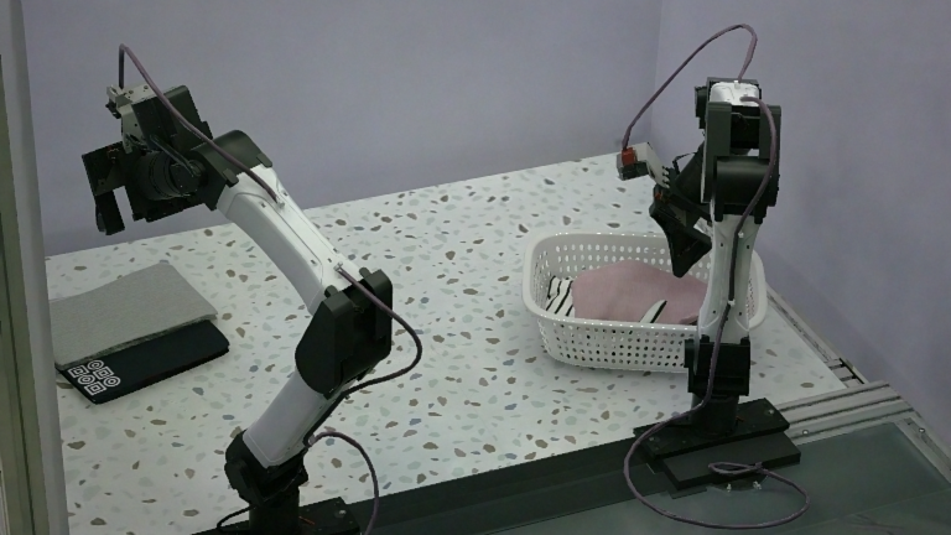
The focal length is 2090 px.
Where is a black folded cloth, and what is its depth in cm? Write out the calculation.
Location: (107, 385)
Edge pixels: (74, 386), (226, 339)
Size in pixels = √((226 - 74)² + (386 - 339)²) = 159 px
Actual size ≈ 22.5 cm
Depth = focal length × actual size / size in pixels = 2090 × 22.5 / 159 = 295.8 cm
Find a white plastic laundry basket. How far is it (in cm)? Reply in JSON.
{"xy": [559, 239], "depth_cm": 302.6}
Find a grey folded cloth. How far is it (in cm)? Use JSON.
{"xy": [144, 301], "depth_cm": 297.4}
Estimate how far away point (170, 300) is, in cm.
297.9
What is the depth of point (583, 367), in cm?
292.8
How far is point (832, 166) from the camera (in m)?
2.949
